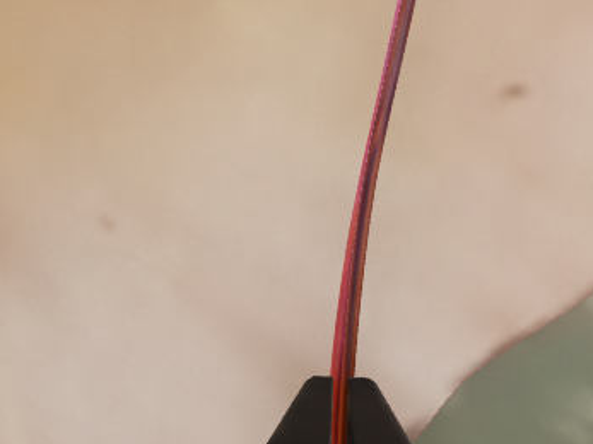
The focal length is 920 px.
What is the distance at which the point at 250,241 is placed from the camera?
0.501 feet

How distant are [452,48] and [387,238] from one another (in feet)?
0.11

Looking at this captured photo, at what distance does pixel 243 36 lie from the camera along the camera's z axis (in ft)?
0.49

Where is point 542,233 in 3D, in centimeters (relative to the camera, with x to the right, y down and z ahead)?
(4.1, 0.2, 15.0)

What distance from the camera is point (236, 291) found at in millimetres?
154

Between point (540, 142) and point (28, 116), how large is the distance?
0.272 ft

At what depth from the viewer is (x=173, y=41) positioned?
14.9 cm

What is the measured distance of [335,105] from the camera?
0.15 meters

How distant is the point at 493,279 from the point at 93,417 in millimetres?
72

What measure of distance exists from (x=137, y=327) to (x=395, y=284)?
0.04m

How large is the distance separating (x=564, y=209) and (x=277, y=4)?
0.06m

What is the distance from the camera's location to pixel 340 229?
0.15 m

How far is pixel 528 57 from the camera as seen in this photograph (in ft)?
0.48

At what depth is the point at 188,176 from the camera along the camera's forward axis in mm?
152

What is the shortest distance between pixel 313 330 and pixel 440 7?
0.186 feet

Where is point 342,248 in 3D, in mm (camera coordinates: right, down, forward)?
(8, 4, 152)

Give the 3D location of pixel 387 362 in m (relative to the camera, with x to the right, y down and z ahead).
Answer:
(0.015, 0.024, 0.155)

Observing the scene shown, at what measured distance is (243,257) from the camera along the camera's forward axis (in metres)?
0.15
